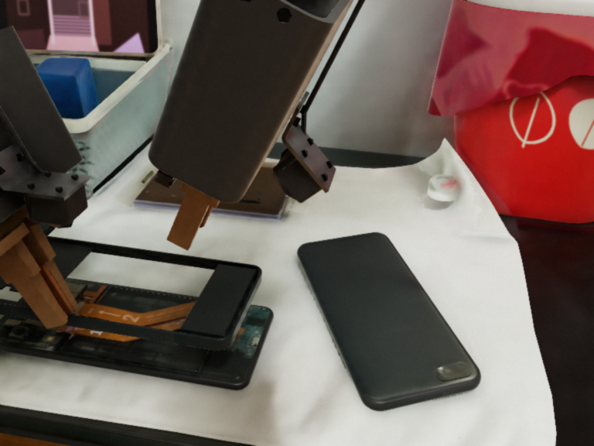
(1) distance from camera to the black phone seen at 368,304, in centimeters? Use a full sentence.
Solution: The black phone seen at 368,304 sits 44.3 cm from the camera.
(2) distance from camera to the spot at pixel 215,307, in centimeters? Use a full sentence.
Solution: The spot at pixel 215,307 sits 38.8 cm from the camera.
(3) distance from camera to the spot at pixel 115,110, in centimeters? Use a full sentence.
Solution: The spot at pixel 115,110 sits 59.9 cm from the camera.
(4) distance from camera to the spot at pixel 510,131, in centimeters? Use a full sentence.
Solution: The spot at pixel 510,131 sits 53.9 cm from the camera.
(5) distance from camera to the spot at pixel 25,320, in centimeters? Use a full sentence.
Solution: The spot at pixel 25,320 sits 42.4 cm from the camera.
